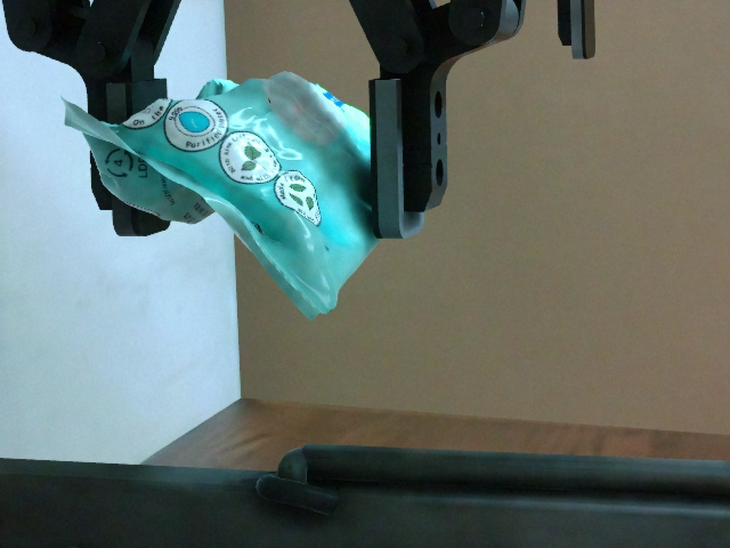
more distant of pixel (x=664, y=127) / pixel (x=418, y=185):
pixel (x=664, y=127)
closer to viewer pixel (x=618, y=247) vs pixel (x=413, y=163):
pixel (x=413, y=163)
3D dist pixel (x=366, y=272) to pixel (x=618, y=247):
20 centimeters
